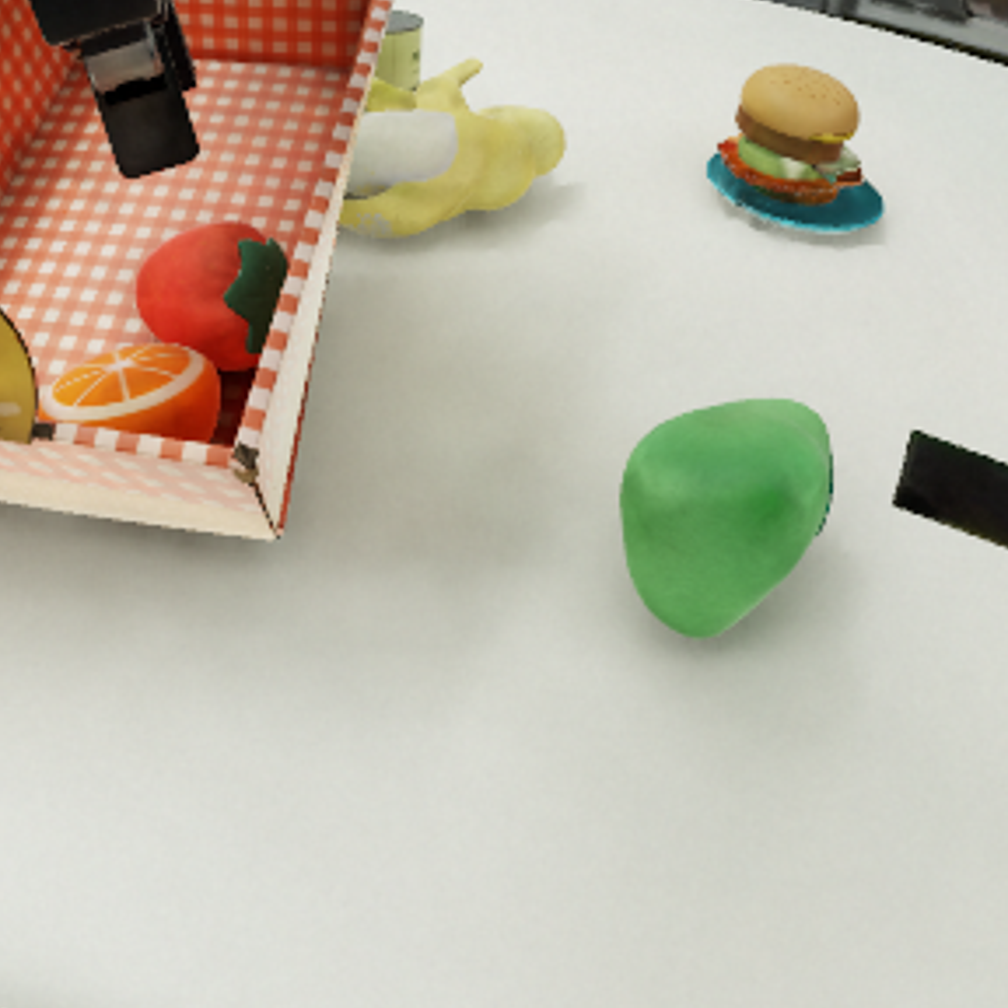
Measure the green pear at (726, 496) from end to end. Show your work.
True span ≈ 6.4 cm
Edges: (726, 402), (726, 630)
Span in pixels = 630 − 402 = 228 px
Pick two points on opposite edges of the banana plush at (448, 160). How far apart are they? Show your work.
True span ≈ 6.7 cm
Edges: (431, 77), (460, 212)
Span in pixels = √((460 − 431)² + (212 − 77)²) = 138 px
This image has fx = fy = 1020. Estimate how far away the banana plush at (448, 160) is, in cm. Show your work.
Distance from the camera = focal length × true span / span in pixels = 1020 × 6.7 / 138 = 49.5 cm
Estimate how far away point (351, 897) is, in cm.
22.1
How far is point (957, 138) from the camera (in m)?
0.610
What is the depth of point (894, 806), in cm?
23.3
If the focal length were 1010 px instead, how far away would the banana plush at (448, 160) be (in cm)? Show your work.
Distance from the camera = focal length × true span / span in pixels = 1010 × 6.7 / 138 = 49.0 cm
